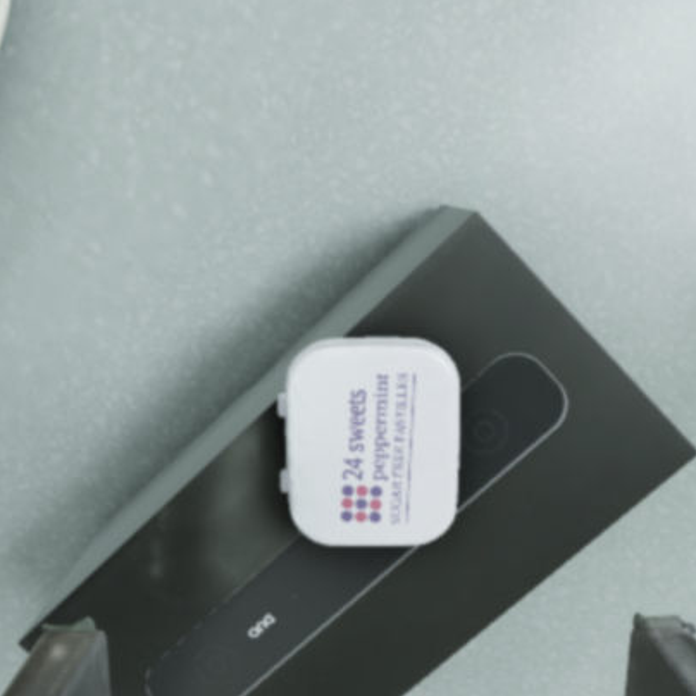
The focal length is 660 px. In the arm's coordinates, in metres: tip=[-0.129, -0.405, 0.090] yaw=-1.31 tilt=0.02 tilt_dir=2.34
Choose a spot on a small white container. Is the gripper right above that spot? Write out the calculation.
Small white container: at (385, 390)
Spot straight below the gripper: (360, 445)
Error right in the image ≈ 0.006 m
Error up in the image ≈ 0.016 m
Image right, in the arm's axes = (cos(yaw), sin(yaw)) = (cos(-1.31), sin(-1.31)) = (0.258, -0.966)
Image up, in the arm's axes = (-sin(yaw), cos(yaw)) = (0.966, 0.258)
Move = error right × image right + error up × image up = 0.006 × (0.258, -0.966) + 0.016 × (0.966, 0.258) = (0.017, -0.002) m
New position = tip + move = (-0.129, -0.405) + (0.017, -0.002) = (-0.112, -0.407) m
Length of the move = √(0.017² + (-0.002)²) = 0.017 m
Lined up (within 0.02 m)? 0.017 < 0.02, so yes
